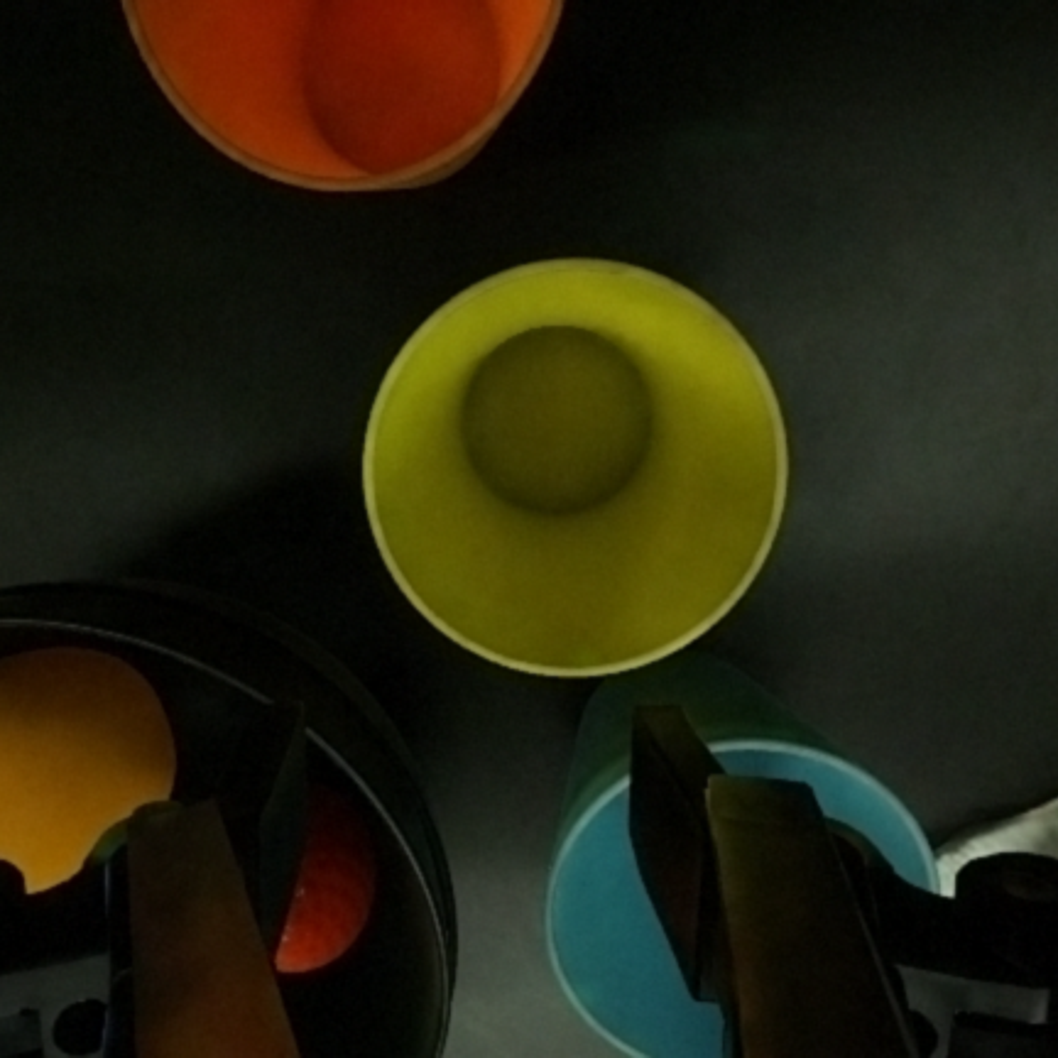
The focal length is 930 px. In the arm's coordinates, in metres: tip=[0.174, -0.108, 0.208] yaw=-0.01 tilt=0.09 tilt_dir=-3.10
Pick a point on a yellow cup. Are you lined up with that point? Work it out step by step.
Yellow cup: pixel (569, 481)
Where the gripper would land: (490, 563)
Error right in the picture ≈ 0.021 m
Error up in the picture ≈ 0.024 m
Picture right, in the arm's axes = (cos(yaw), sin(yaw)) = (cos(-0.01), sin(-0.01)) = (1.000, -0.010)
Picture up, in the arm's axes = (-sin(yaw), cos(yaw)) = (0.010, 1.000)
Move = error right × picture right + error up × picture up = 0.021 × (1.000, -0.010) + 0.024 × (0.010, 1.000) = (0.021, 0.024) m
Goal = tip + move = (0.174, -0.108) + (0.021, 0.024) = (0.195, -0.084) m
Length of the move = √(0.021² + 0.024²) = 0.032 m
Lined up (within 0.02 m)? 0.032 ≥ 0.02, so no
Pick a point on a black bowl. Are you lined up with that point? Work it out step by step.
Black bowl: pixel (263, 633)
Where the gripper would land: (490, 563)
Error right in the picture ≈ -0.048 m
Error up in the picture ≈ 0.000 m
Picture right, in the arm's axes = (cos(yaw), sin(yaw)) = (cos(-0.01), sin(-0.01)) = (1.000, -0.010)
Picture up, in the arm's axes = (-sin(yaw), cos(yaw)) = (0.010, 1.000)
Move = error right × picture right + error up × picture up = -0.048 × (1.000, -0.010) + 0.000 × (0.010, 1.000) = (-0.048, 0.000) m
Goal = tip + move = (0.174, -0.108) + (-0.048, 0.000) = (0.126, -0.108) m
Length of the move = √((-0.048)² + 0.000²) = 0.048 m
Lined up (within 0.02 m)? 0.048 ≥ 0.02, so no
